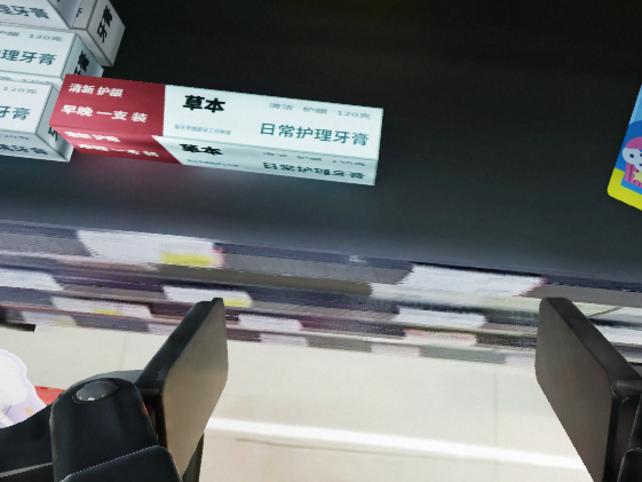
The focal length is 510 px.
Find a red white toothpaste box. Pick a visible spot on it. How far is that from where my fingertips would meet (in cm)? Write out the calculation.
Where the fingertips would meet: at (380, 321), depth ≈ 13.0 cm
Red white toothpaste box: at (133, 128), depth ≈ 34.8 cm
Ahead = object depth - fingertip depth = 34.8 - 13.0 = 21.8 cm
Right of the fingertips ≈ -16.2 cm
Down from the fingertips ≈ -8.3 cm
Straight-line distance = sqrt(ahead^2 + right^2 + down^2) = sqrt(21.8^2 + (-16.2)^2 + (-8.3)^2) = 28.4 cm
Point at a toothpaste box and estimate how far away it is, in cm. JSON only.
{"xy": [90, 26], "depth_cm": 37.8}
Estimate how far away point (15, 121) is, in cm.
34.6
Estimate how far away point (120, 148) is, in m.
0.373
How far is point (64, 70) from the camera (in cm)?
36.3
